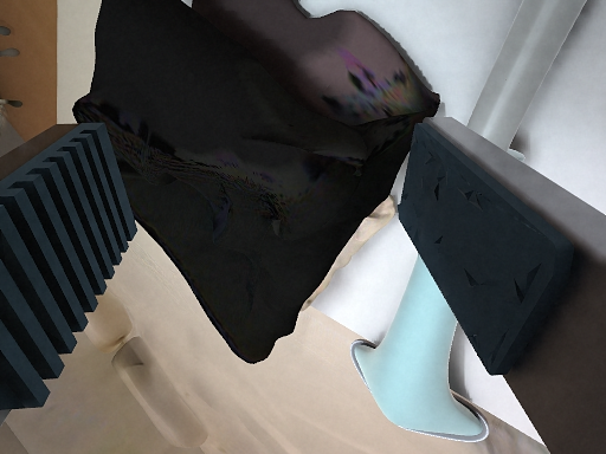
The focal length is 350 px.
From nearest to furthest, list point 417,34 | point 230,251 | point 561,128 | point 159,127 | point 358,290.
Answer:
point 561,128
point 417,34
point 159,127
point 230,251
point 358,290

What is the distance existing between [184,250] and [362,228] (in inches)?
6.44

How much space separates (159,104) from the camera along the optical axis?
23.8 centimetres

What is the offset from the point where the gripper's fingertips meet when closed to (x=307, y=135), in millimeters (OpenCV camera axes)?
(10, -42, 128)

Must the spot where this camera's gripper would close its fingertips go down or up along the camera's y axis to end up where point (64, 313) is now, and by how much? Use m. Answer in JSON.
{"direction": "down", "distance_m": 0.023}

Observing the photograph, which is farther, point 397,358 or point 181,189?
point 181,189

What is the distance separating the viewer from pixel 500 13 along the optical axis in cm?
18.5

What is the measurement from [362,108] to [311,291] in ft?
0.449

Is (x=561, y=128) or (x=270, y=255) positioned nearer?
(x=561, y=128)

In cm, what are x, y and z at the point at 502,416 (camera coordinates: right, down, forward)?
(17.4, 16.5, 30.6)

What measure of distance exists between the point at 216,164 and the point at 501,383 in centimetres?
28.7

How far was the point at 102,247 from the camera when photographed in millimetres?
62

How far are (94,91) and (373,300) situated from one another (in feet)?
0.972

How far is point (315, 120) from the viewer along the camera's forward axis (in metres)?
0.231

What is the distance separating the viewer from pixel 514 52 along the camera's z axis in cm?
16.2

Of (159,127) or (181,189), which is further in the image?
(181,189)

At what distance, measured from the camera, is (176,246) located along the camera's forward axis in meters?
0.318

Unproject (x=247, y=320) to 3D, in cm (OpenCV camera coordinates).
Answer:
(-4.7, 8.0, 29.8)

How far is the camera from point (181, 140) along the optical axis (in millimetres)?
238

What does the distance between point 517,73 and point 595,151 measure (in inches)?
2.67

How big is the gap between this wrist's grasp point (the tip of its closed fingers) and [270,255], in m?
0.185

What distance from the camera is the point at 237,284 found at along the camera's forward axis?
301 mm

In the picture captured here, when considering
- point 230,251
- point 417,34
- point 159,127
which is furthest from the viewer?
point 230,251

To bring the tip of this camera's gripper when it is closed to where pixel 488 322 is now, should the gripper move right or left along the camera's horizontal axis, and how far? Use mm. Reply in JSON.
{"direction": "right", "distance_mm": 33}

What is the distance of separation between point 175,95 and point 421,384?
0.882 ft

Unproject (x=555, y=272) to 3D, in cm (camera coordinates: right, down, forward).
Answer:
(2.6, 0.5, 3.6)

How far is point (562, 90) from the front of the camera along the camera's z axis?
0.603 feet
